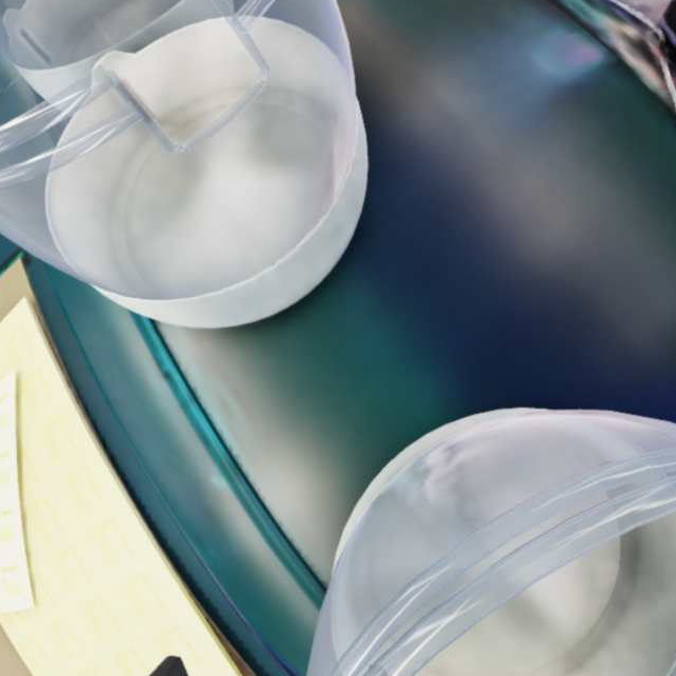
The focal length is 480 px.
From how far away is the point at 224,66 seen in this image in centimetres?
25.7

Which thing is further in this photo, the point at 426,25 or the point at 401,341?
the point at 426,25

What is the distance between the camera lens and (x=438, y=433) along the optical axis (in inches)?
7.29

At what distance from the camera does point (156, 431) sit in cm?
24.8

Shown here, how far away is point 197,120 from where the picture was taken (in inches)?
11.10

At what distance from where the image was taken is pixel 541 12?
28.5 centimetres

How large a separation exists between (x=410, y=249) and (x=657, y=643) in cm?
24.3

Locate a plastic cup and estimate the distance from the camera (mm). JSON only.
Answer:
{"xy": [218, 193], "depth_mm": 133}

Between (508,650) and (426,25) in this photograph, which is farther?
(426,25)

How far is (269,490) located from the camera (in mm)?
246

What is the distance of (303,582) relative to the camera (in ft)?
0.74

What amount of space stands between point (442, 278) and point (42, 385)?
24.3cm

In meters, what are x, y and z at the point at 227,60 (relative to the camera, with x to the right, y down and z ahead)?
(-0.066, -0.165, 0.252)

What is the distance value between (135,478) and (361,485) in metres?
0.13

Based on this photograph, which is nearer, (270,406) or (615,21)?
(270,406)

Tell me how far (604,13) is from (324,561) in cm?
43.2

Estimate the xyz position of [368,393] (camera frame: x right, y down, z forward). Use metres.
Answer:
(0.016, 0.029, 0.250)

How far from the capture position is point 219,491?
239 millimetres
